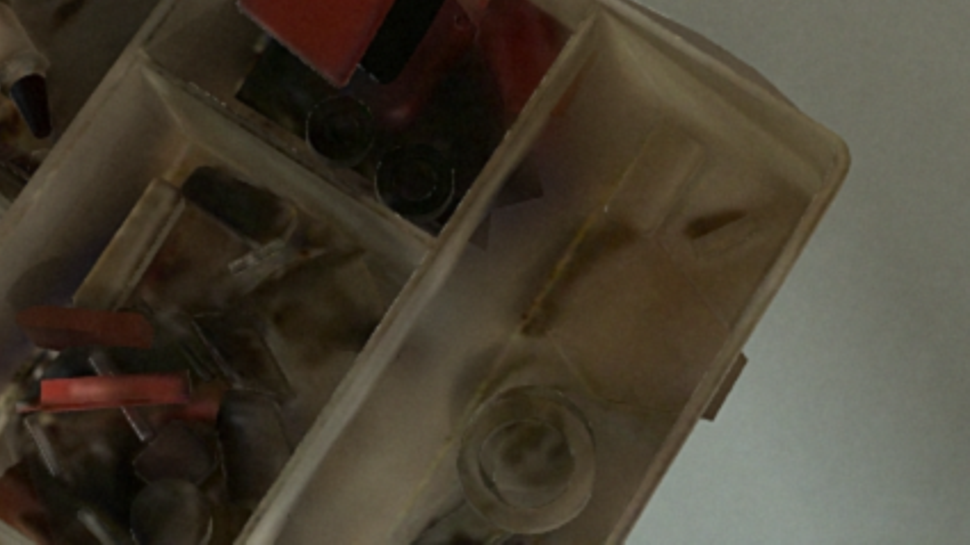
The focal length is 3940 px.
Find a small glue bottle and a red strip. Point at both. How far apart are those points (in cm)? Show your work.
Small glue bottle: pixel (1, 30), depth ≈ 94.6 cm
Red strip: pixel (115, 386), depth ≈ 87.8 cm
Difference in the image plane ≈ 8.7 cm
Depth difference = 94.6 - 87.8 = 6.8 cm
Total distance = √(difference in the image plane² + depth difference²) = √(8.7² + 6.8²) = 11.0 cm
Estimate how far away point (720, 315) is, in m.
0.90
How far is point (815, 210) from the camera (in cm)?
87.4
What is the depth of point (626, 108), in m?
0.92
